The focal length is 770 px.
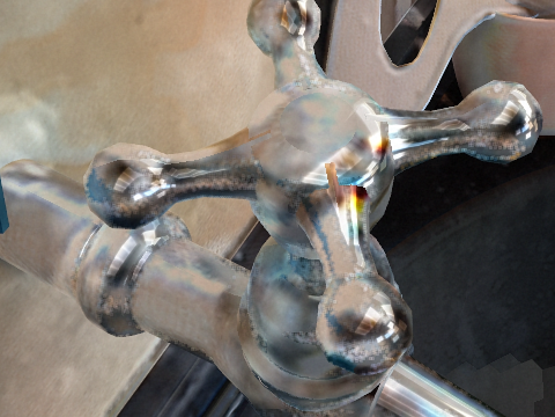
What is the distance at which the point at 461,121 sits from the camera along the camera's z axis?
0.08m

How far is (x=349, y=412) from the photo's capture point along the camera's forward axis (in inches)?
4.67

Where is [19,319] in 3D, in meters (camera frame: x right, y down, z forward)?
(-0.059, 0.025, 0.179)

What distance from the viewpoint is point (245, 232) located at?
26.8 centimetres

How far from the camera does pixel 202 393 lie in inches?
9.49

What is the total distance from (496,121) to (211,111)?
0.482 ft

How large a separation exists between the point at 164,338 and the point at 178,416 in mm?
102

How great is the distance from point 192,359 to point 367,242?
0.557 ft

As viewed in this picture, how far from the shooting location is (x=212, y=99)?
218mm

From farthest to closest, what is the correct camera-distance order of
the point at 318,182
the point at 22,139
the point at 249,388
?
the point at 22,139
the point at 249,388
the point at 318,182

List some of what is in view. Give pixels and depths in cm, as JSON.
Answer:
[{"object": "silver tap handle", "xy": [294, 140], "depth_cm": 7.7}]

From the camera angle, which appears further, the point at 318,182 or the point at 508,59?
the point at 508,59

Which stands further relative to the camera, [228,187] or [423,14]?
[423,14]

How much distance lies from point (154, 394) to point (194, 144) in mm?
75

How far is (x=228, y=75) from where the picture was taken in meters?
0.22

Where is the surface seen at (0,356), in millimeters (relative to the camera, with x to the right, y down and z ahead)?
(-63, 34, 178)

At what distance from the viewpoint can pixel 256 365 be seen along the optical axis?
4.44 inches

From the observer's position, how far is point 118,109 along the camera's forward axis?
183 mm
